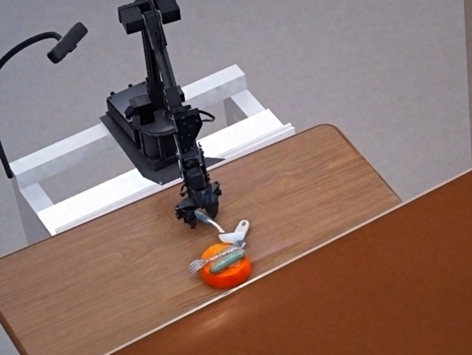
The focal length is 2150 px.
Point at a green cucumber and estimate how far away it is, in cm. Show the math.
Pixel: (225, 260)
Edge pixels: (208, 271), (245, 250)
Apparent span = √((245 - 208)² + (271 - 250)²) = 43 px
Real span ≈ 7.7 cm
Distance = focal length × real span / apparent span = 2150 × 7.7 / 43 = 385.0 cm
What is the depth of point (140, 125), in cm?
408.1
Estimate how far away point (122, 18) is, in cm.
385.6
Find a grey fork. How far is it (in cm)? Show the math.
Pixel: (199, 263)
Edge pixels: (189, 269), (244, 241)
Apparent span = √((244 - 189)² + (269 - 241)²) = 62 px
Real span ≈ 11.3 cm
Distance = focal length × real span / apparent span = 2150 × 11.3 / 62 = 391.9 cm
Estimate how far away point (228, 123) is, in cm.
442.5
